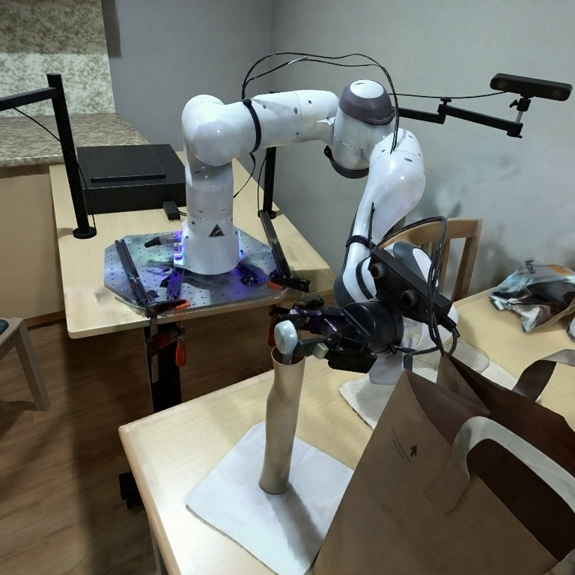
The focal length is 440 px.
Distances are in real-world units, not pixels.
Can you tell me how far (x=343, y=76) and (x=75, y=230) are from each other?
4.779 feet

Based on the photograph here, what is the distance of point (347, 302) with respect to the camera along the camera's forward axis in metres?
0.766

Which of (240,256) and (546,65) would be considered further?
(546,65)

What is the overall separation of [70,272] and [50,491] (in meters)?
0.814

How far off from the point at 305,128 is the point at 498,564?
33.35 inches

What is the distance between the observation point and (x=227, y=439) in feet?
2.540

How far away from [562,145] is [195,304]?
118.4 centimetres

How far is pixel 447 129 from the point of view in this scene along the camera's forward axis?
1.668 meters

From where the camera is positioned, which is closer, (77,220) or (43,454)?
(77,220)

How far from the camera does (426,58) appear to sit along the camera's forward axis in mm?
1677

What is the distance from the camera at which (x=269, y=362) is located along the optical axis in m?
2.050

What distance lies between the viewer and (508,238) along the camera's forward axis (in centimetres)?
155.3

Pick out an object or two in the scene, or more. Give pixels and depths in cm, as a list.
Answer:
- cardboard tube [279,423]: 59.5 cm
- measuring spoon [284,339]: 52.1 cm
- snack bag [533,282]: 114.5 cm

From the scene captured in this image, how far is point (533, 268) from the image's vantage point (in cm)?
117.0

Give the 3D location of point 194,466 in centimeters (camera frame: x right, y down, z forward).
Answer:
(-15.3, 29.4, 72.7)

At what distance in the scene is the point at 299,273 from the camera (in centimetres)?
122.9

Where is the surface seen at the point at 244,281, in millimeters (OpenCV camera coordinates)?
(-111, -16, 1142)

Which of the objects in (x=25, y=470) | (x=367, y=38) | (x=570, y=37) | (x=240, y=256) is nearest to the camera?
(x=240, y=256)
